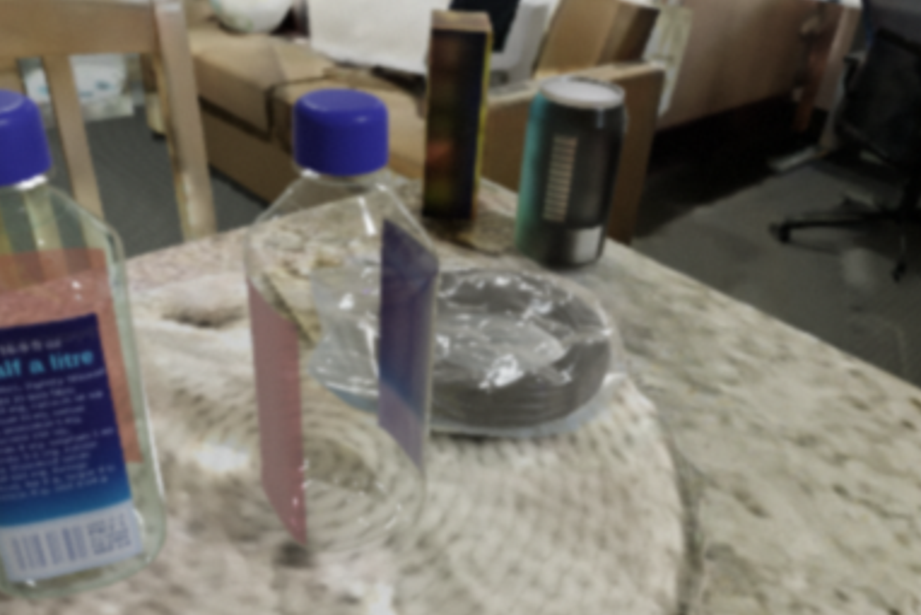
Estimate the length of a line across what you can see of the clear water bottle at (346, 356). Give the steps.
True span ~ 6.6 cm
Edge pixels: (253, 356), (433, 356)
Span in pixels = 433 - 253 = 180 px
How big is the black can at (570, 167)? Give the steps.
True span ~ 13.0 cm
Edge pixels: (558, 269), (582, 77)
Span in pixels = sqrt((582 - 558)**2 + (269 - 77)**2) = 193 px
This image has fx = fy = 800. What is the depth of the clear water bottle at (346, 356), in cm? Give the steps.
Distance from the camera = focal length * true span / span in pixels = 800 * 6.6 / 180 = 29.3 cm
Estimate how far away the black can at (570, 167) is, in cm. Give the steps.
Distance from the camera = focal length * true span / span in pixels = 800 * 13.0 / 193 = 53.9 cm
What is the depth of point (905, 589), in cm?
34.2
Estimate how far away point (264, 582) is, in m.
0.311
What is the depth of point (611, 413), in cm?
42.1
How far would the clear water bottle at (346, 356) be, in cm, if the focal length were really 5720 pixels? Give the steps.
Distance from the camera = focal length * true span / span in pixels = 5720 * 6.6 / 180 = 209.7 cm
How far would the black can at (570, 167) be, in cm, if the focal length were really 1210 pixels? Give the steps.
Distance from the camera = focal length * true span / span in pixels = 1210 * 13.0 / 193 = 81.5 cm
